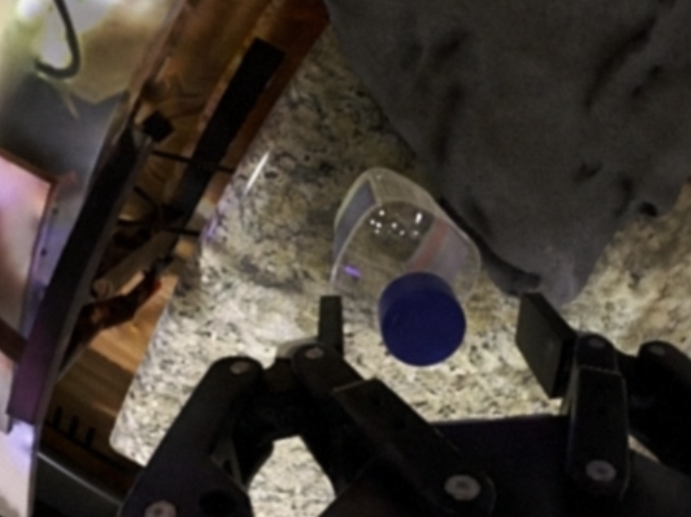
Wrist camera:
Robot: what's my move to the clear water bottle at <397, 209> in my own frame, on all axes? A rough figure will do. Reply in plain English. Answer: Should be 1 centimeter to the left, 3 centimeters up and 4 centimeters forward.
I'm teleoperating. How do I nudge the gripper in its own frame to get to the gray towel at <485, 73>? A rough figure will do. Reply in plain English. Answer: The TCP reaches the gray towel at <485, 73> after a tool-frame translation of 5 centimeters to the right, 9 centimeters up and 12 centimeters forward.
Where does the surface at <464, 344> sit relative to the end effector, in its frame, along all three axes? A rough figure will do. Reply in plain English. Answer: Roughly 6 centimeters to the right, 11 centimeters down and 17 centimeters forward.
